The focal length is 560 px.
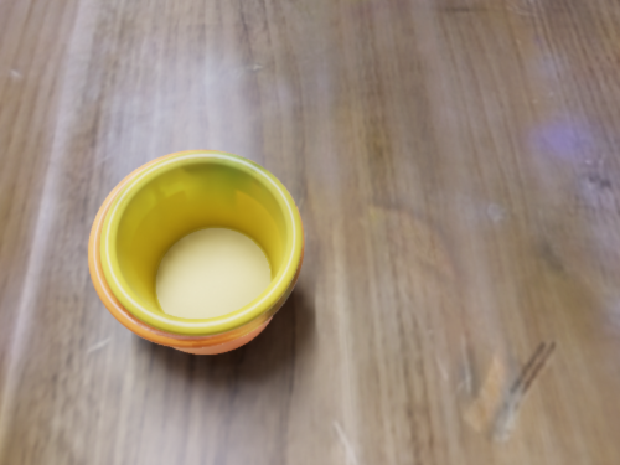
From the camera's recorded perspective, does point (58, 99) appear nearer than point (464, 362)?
No

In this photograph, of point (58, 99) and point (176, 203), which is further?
point (58, 99)

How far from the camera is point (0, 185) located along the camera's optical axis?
0.21 meters

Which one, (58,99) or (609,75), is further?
(609,75)

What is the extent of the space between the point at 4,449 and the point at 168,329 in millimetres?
75

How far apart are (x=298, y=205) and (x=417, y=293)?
0.05 meters

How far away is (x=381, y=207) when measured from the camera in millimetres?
211

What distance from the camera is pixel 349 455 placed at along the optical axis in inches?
6.82

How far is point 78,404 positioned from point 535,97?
208 millimetres

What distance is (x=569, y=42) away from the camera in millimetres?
252

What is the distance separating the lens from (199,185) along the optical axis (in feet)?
0.57

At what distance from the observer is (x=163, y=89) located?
0.23 m

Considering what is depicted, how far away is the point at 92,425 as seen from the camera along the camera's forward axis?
17.2 cm

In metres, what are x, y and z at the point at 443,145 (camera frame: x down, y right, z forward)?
(-0.034, 0.052, 0.225)

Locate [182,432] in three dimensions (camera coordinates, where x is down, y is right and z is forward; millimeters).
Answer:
(62, -39, 173)

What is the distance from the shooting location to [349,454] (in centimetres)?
17.3

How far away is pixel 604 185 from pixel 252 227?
0.14 metres
